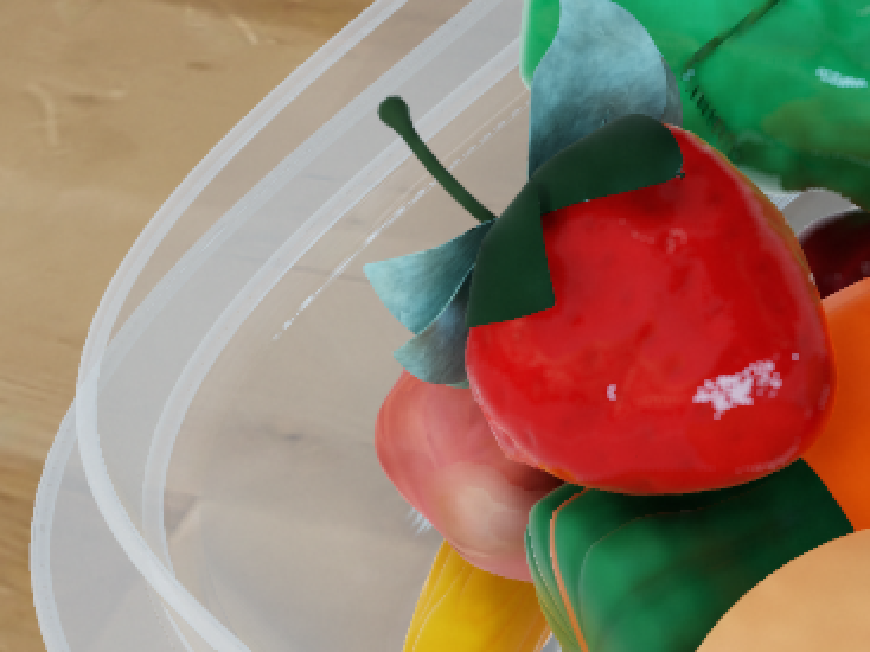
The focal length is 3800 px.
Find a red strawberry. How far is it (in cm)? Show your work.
Pixel: (624, 356)
Endpoints: (415, 376), (756, 187)
Apparent size = sqrt((756 - 415)^2 + (376 - 187)^2) = 390 px
Physical size: about 3.8 cm
Distance from the camera = focal length * physical size / apparent size = 3800 * 3.8 / 390 = 37.0 cm
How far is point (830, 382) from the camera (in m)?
0.355
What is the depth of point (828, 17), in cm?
38.9
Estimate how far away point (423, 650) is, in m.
0.402
